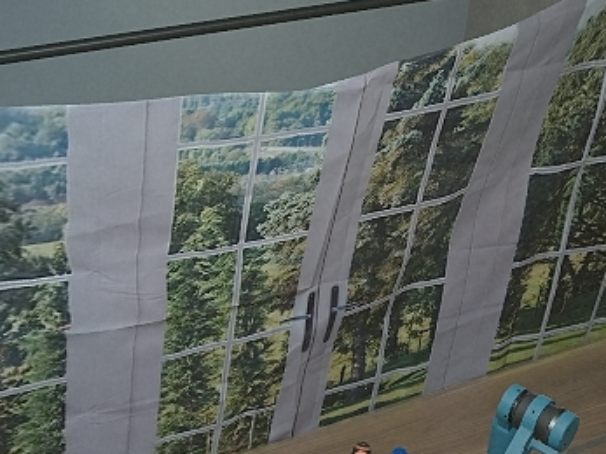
the spot at pixel (229, 196) distance from viewpoint: 5.3 feet
the spot at pixel (234, 65) depth beyond the spot at pixel (374, 201): 2.3 feet
sensor-to-spot at pixel (168, 198) distance: 5.1 feet
camera range gap the spot at pixel (549, 245) over the spot at pixel (46, 393): 1.4 feet
dist the spot at pixel (234, 65) to the spot at pixel (549, 245): 2.8 feet
